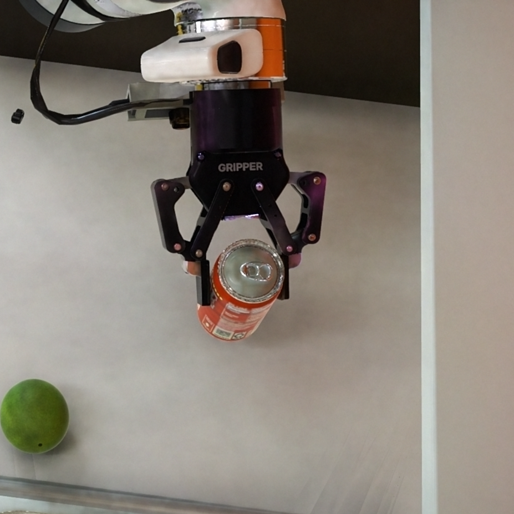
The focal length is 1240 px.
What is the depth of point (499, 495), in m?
0.434
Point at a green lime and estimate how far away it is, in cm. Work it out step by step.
Pixel: (38, 401)
Edge pixels: (34, 378), (34, 453)
Size in the image = 453 − 378 = 75 px
Real size ≈ 6.0 cm
Depth = focal length × real size / size in the image = 1240 × 6.0 / 75 = 99.2 cm
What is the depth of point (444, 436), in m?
0.448
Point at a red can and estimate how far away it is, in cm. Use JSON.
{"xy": [242, 283], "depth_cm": 97.5}
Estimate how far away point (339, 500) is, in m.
1.018
